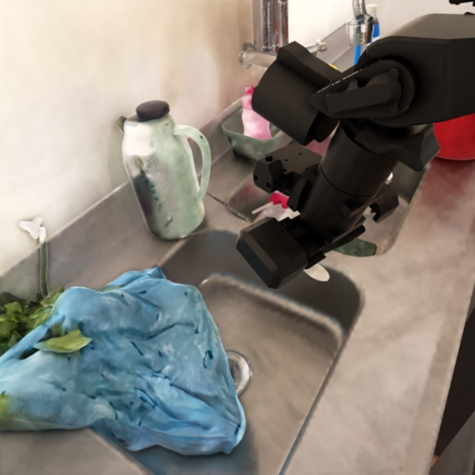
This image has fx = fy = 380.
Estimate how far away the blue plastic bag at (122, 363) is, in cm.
54.6
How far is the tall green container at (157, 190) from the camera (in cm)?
63.0
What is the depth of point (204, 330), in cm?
63.1
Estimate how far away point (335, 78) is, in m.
0.28
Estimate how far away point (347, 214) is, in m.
0.33
